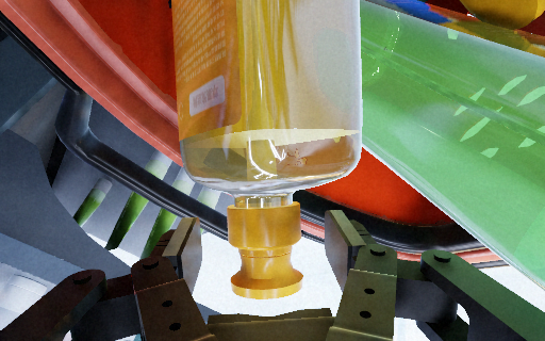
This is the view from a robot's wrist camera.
1. Robot hand: nearer to point (393, 226) or to point (418, 213)? Format: JSON
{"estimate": "point (393, 226)"}
2. In 3D, how far are the fingertips from point (5, 109)? I need it in centimetres. A rough figure will do. Format: JSON
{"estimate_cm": 32}
